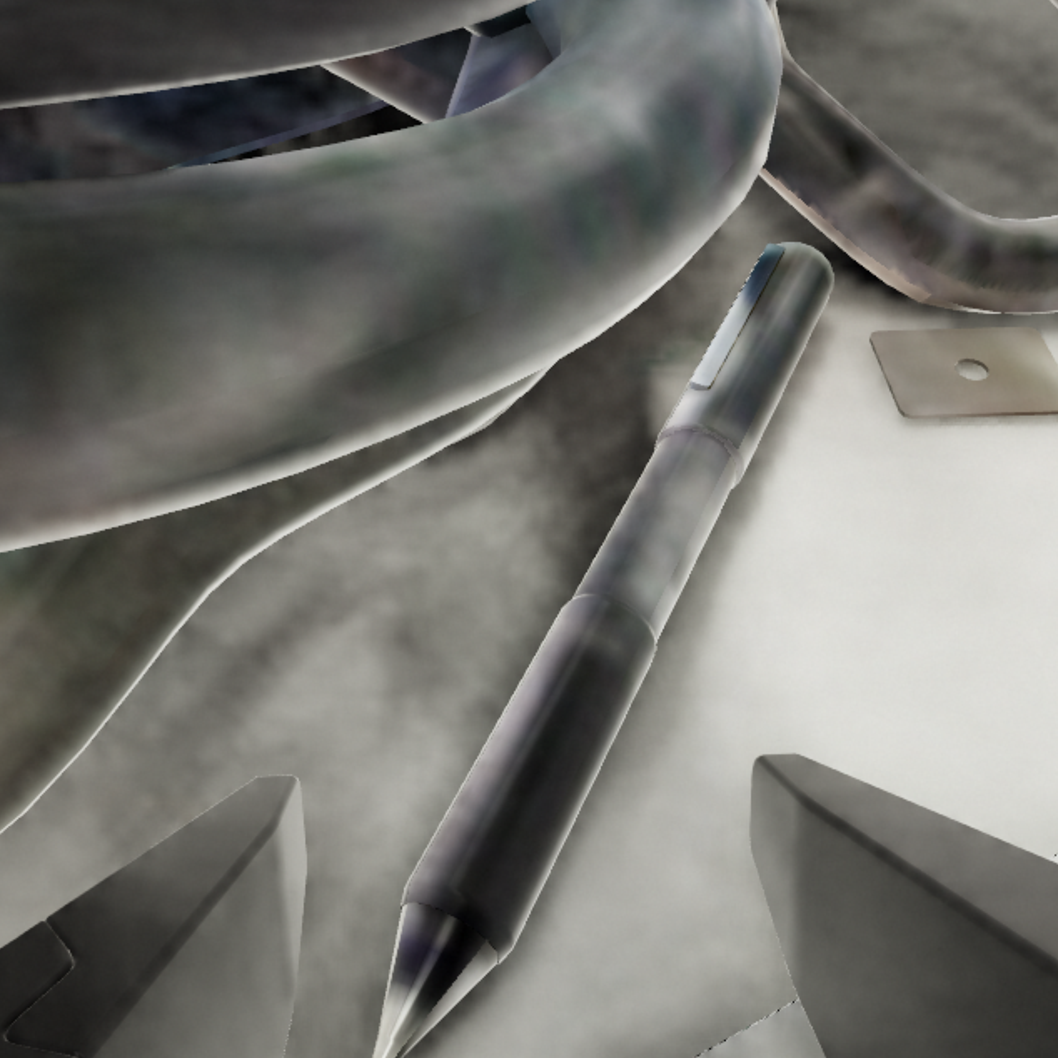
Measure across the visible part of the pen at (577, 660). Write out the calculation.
Real span ≈ 1.2 cm
Edge pixels: (542, 642), (637, 690)
Apparent span = √((637 − 542)² + (690 − 642)²) = 106 px
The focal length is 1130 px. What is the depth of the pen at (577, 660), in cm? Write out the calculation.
Distance from the camera = focal length × real span / apparent span = 1130 × 1.2 / 106 = 12.8 cm
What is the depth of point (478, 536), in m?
0.157
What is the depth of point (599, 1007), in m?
0.115
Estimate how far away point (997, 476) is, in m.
0.163
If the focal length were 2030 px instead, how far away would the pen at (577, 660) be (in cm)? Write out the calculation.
Distance from the camera = focal length × real span / apparent span = 2030 × 1.2 / 106 = 23.0 cm
